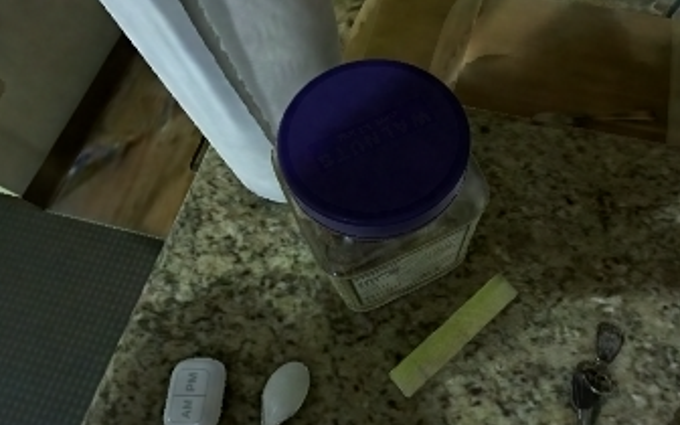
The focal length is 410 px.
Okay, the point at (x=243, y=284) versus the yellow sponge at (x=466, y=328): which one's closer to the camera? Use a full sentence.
In the comparison between the point at (x=243, y=284) and the yellow sponge at (x=466, y=328), the closer to the camera is the yellow sponge at (x=466, y=328).
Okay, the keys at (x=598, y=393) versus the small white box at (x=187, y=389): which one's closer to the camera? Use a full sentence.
In the comparison between the keys at (x=598, y=393) and the small white box at (x=187, y=389), the closer to the camera is the keys.
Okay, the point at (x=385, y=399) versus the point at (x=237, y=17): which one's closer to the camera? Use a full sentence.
In the comparison between the point at (x=385, y=399) and the point at (x=237, y=17), the closer to the camera is the point at (x=237, y=17).
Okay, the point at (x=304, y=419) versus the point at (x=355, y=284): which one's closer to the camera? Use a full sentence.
In the comparison between the point at (x=304, y=419) and the point at (x=355, y=284), the closer to the camera is the point at (x=355, y=284).
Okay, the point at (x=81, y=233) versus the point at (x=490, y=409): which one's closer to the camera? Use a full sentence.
In the comparison between the point at (x=81, y=233) and the point at (x=490, y=409), the closer to the camera is the point at (x=490, y=409).
